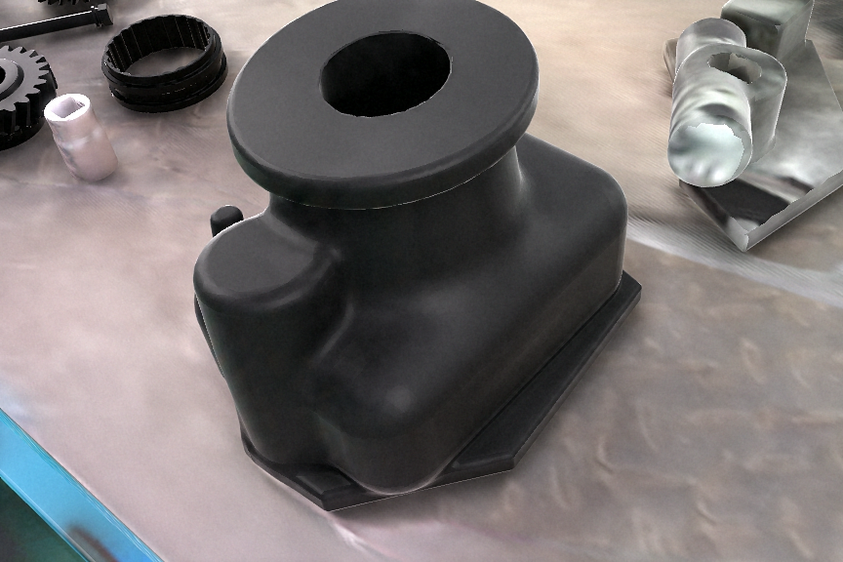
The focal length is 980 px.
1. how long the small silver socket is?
It comes to about 44 millimetres.
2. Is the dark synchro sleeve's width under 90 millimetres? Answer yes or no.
Yes.
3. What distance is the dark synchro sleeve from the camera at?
Approximately 561 millimetres.
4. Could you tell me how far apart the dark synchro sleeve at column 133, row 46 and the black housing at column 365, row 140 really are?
I'd say 329 millimetres.
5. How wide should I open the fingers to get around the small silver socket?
24 millimetres wide.
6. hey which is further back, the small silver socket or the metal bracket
The small silver socket is further away.
